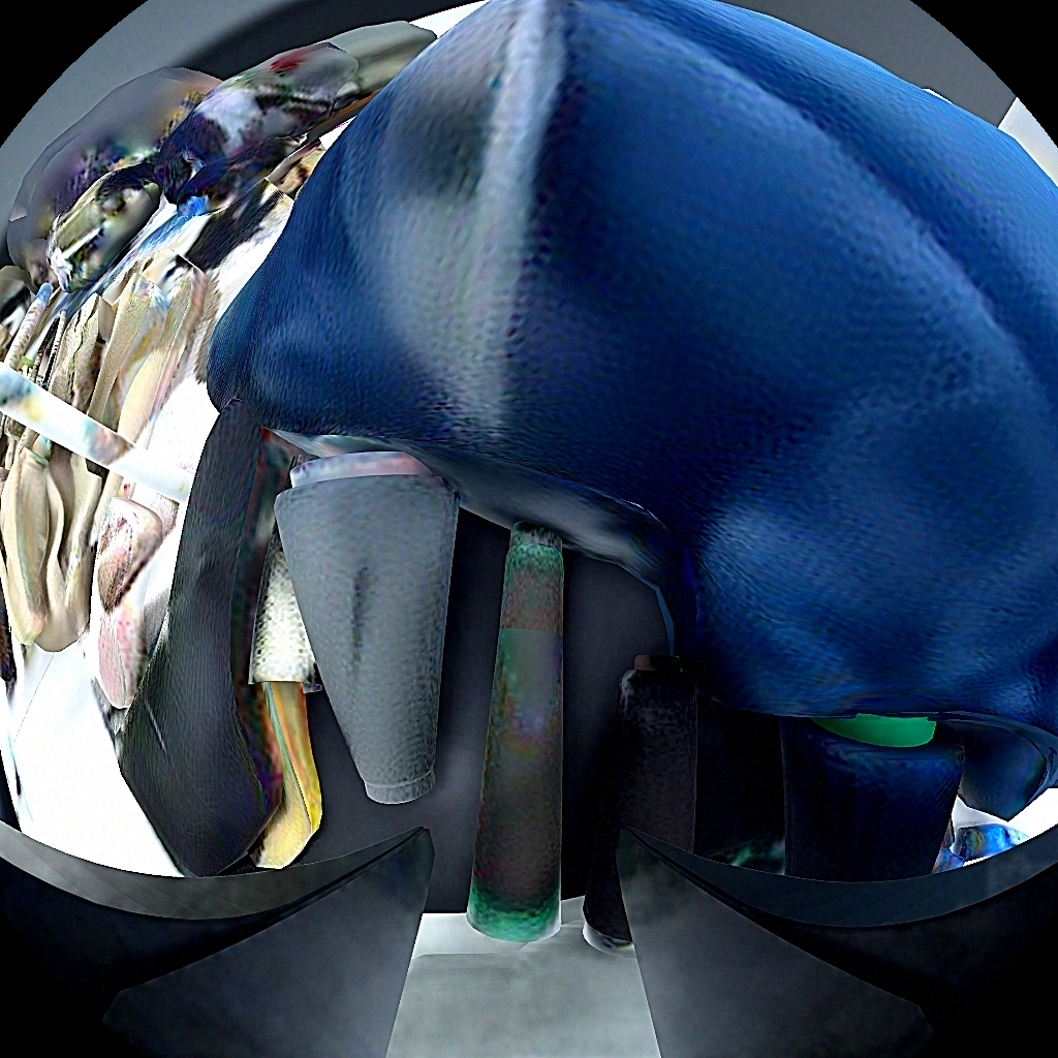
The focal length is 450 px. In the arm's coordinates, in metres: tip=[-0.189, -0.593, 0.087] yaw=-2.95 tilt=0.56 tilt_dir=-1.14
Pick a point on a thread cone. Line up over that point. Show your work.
Thread cone: at (532, 703)
Spot straight below the gripper: (539, 806)
Offset right in the picture ~ -0.002 m
Offset up in the picture ~ 0.032 m
Picture right, in the arm's axes = (cos(yaw), sin(yaw)) = (cos(-2.95), sin(-2.95)) = (-0.982, -0.190)
Picture up, in the arm's axes = (-sin(yaw), cos(yaw)) = (0.190, -0.982)
Move = offset right * picture right + offset up * picture up = -0.002 * (-0.982, -0.190) + 0.032 * (0.190, -0.982) = (0.008, -0.031) m
New position = tip + move = (-0.189, -0.593) + (0.008, -0.031) = (-0.181, -0.624) m
Length of the move = sqrt(0.008**2 + (-0.031)**2) = 0.032 m
Lined up to begin with (within 0.02 m)? 0.032 >= 0.02, so no
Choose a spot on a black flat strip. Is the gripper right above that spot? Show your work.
Black flat strip: at (227, 750)
Spot straight below the gripper: (539, 806)
Offset right in the picture ~ -0.114 m
Offset up in the picture ~ 0.003 m
Picture right, in the arm's axes = (cos(yaw), sin(yaw)) = (cos(-2.95), sin(-2.95)) = (-0.982, -0.190)
Picture up, in the arm's axes = (-sin(yaw), cos(yaw)) = (0.190, -0.982)
Move = offset right * picture right + offset up * picture up = -0.114 * (-0.982, -0.190) + 0.003 * (0.190, -0.982) = (0.113, 0.019) m
New position = tip + move = (-0.189, -0.593) + (0.113, 0.019) = (-0.076, -0.574) m
Length of the move = sqrt(0.113**2 + 0.019**2) = 0.115 m
Lined up (within 0.02 m)? 0.115 >= 0.02, so no
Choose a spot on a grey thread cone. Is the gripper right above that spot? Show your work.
Grey thread cone: at (389, 578)
Spot straight below the gripper: (539, 806)
Offset right in the picture ~ -0.039 m
Offset up in the picture ~ 0.067 m
Picture right, in the arm's axes = (cos(yaw), sin(yaw)) = (cos(-2.95), sin(-2.95)) = (-0.982, -0.190)
Picture up, in the arm's axes = (-sin(yaw), cos(yaw)) = (0.190, -0.982)
Move = offset right * picture right + offset up * picture up = -0.039 * (-0.982, -0.190) + 0.067 * (0.190, -0.982) = (0.051, -0.058) m
New position = tip + move = (-0.189, -0.593) + (0.051, -0.058) = (-0.138, -0.651) m
Length of the move = sqrt(0.051**2 + (-0.058)**2) = 0.077 m
Lined up (within 0.02 m)? 0.077 >= 0.02, so no
